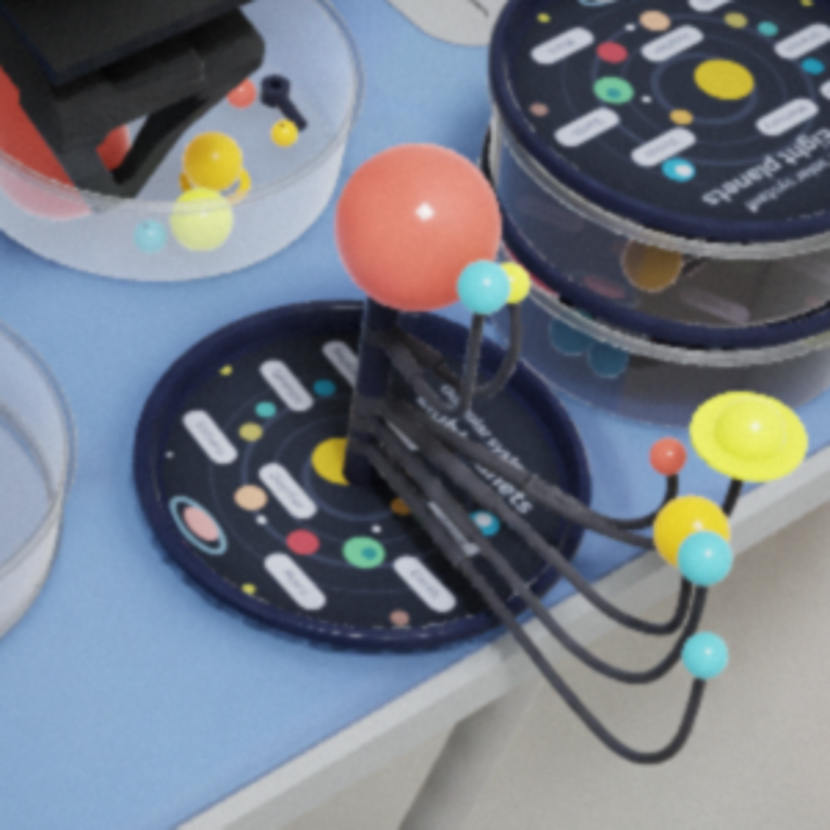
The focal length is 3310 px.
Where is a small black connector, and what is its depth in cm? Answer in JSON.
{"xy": [279, 86], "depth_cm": 101.2}
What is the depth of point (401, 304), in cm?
83.3
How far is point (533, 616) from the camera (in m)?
0.885
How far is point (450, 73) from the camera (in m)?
1.035
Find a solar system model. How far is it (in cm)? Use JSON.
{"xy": [335, 409], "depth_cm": 92.6}
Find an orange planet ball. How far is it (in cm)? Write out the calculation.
Position in the image: (213, 153)
Edge pixels: (182, 162), (242, 162)
Span in the image = 242 - 182 = 60 px
Actual span ≈ 1.8 cm
Depth = focal length * actual span / span in the image = 3310 * 1.8 / 60 = 99.3 cm
